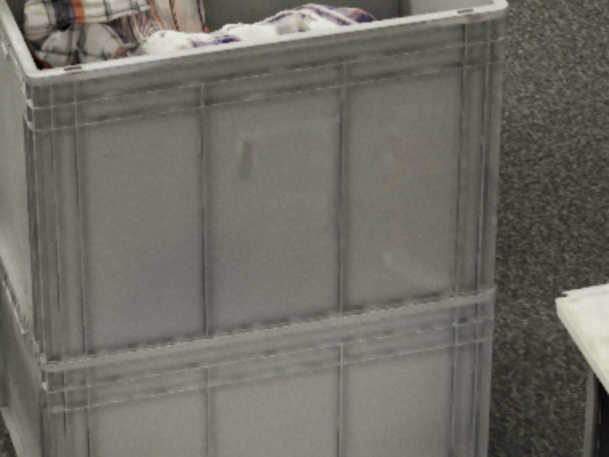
Determine whether the crate at pixel (371, 443) is located at a distance greater than 2 m from the camera.
=> yes
Distance from camera to the surface at (307, 387): does it exceed 9 m?
=> no
What distance is the surface at (320, 3) from the camera at?
=> 4.26 m
Please report the distance between the lens and the surface at (350, 446).
=> 4.19 m
Depth estimate for the surface at (502, 331), please.
=> 4.60 m
Which one is deeper in the image, the surface at (517, 357) or the surface at (382, 98)?
=> the surface at (517, 357)
Range to the surface at (342, 438)?
=> 4.18 m
